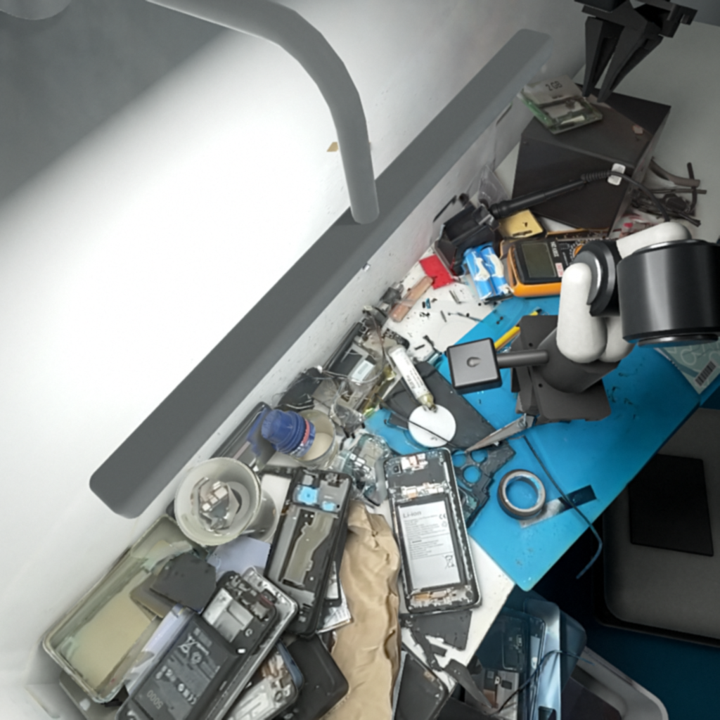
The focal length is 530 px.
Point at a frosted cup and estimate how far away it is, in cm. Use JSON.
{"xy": [228, 467], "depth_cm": 54.5}
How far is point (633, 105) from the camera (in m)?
0.708
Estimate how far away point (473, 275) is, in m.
0.741
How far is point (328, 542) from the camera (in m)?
0.563
